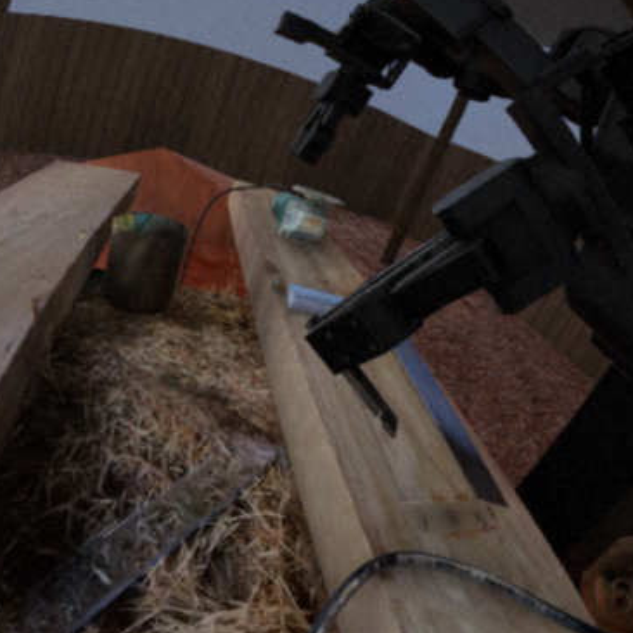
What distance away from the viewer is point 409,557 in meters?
0.219

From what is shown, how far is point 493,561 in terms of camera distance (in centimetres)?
25.7

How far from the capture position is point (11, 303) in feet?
1.018

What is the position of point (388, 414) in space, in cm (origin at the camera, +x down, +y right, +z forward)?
(5.7, 4.2, 25.6)

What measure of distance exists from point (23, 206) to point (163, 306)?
247 millimetres

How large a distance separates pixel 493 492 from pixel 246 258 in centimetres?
53.0

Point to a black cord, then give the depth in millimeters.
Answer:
(412, 559), 219 millimeters

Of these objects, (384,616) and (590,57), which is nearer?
(590,57)

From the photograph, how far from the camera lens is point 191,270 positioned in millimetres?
2012

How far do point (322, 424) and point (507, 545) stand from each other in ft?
0.551

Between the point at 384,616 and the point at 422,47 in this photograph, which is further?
the point at 422,47

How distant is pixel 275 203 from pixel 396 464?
61.8 cm

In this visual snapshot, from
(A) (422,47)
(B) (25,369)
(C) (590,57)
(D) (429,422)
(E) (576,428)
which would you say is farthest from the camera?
(A) (422,47)

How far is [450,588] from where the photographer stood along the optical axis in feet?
0.739

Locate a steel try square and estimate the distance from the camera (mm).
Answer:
[419,372], 463 mm

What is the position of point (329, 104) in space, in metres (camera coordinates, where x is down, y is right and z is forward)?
(-0.287, 0.016, 0.565)

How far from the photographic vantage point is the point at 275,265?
620 mm

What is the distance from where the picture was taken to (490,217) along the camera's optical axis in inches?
6.78

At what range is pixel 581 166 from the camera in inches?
6.62
